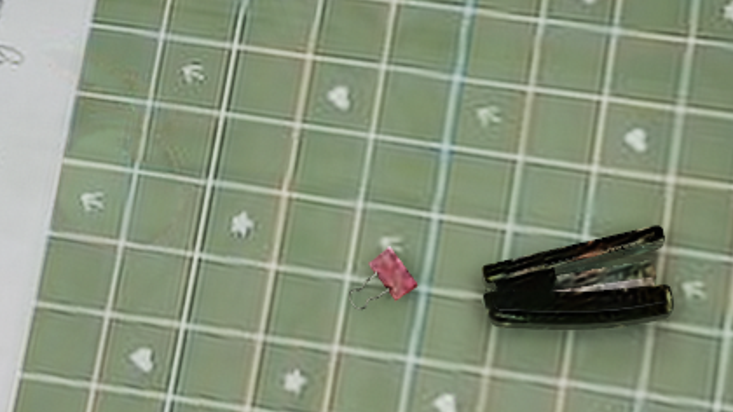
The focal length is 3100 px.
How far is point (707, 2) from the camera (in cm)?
204.8
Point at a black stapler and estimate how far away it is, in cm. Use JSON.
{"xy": [576, 297], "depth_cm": 195.9}
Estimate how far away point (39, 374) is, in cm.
198.7
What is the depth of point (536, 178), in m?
2.02
